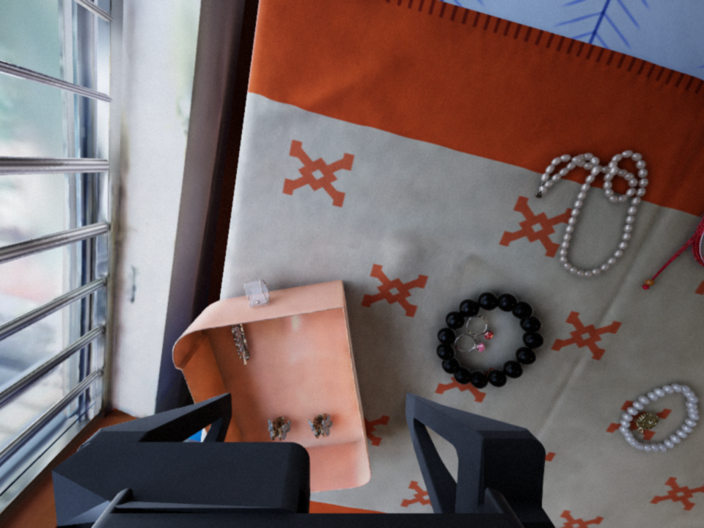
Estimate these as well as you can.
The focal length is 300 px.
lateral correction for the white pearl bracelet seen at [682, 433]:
right
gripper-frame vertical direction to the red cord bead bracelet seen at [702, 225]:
up
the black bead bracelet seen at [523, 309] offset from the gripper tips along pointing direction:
0.079 m
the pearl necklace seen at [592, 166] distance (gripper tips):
0.254 m
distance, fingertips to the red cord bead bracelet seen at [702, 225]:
0.318 m
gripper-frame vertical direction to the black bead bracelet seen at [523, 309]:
up
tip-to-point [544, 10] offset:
0.147 m to the right, 0.240 m up and 0.055 m forward
